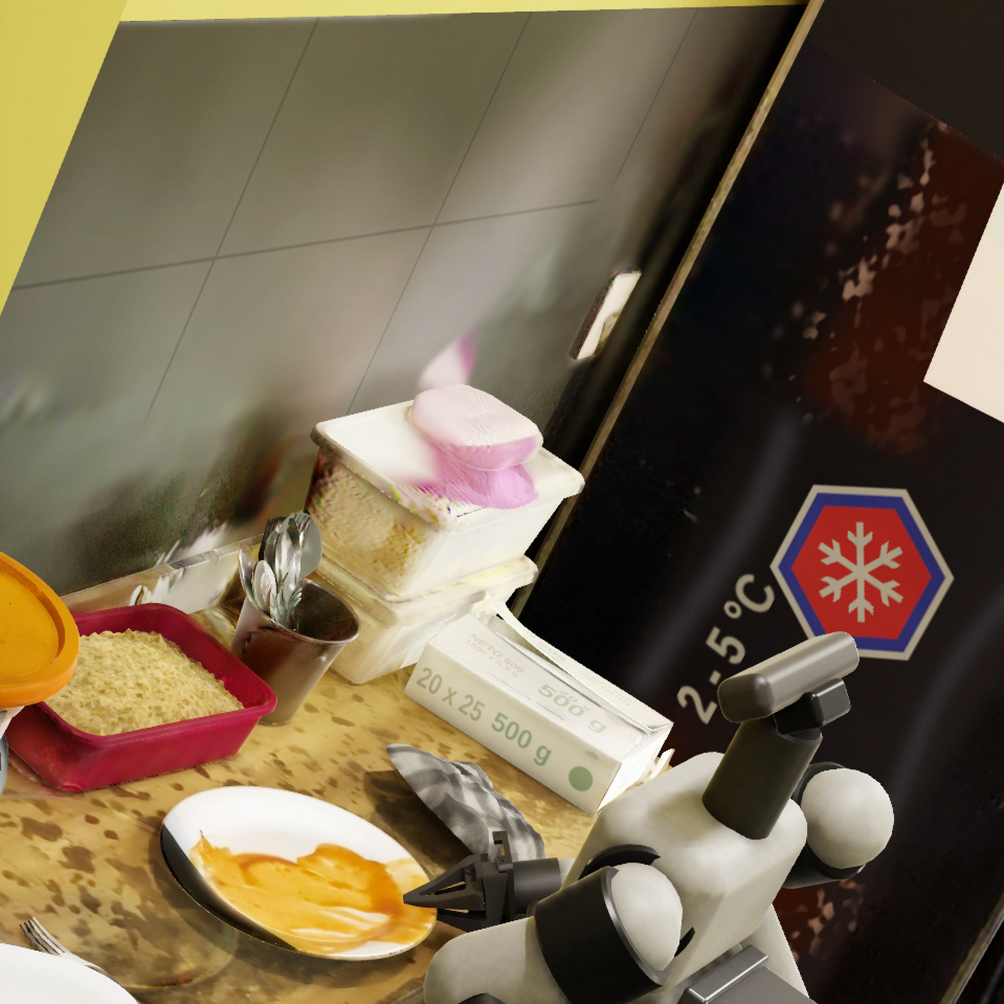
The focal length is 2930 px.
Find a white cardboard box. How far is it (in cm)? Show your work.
Position in the image: (529, 719)
Edges: (435, 635), (646, 773)
Size in the image = √((646 - 435)² + (773 - 635)²) = 252 px
Actual size ≈ 27.9 cm
Distance from the camera = focal length × actual size / size in the image = 2930 × 27.9 / 252 = 324.4 cm
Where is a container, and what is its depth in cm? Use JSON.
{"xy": [362, 477], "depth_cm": 305.0}
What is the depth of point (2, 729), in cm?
231.6
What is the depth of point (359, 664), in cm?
311.0
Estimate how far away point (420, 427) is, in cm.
318.7
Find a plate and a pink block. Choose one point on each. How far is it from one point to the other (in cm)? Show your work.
Plate: pixel (248, 870), depth ≈ 270.8 cm
Pink block: pixel (453, 418), depth ≈ 318.6 cm
Gap in the image plane ≈ 45.8 cm
Depth gap = 318.6 - 270.8 = 47.8 cm
Total distance = √(gap in the image plane² + depth gap²) = √(45.8² + 47.8²) = 66.2 cm
